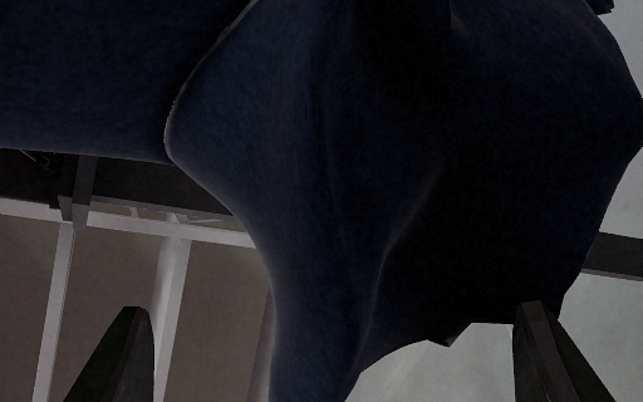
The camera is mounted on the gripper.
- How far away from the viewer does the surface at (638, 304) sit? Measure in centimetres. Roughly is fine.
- around 122cm
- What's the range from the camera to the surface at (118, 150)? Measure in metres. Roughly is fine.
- around 0.22m
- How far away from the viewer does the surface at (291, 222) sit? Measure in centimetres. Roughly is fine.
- around 15cm
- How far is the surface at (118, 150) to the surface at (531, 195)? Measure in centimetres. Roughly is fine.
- around 13cm
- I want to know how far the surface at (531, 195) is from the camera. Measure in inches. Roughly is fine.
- around 8in
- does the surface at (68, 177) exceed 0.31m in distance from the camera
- yep
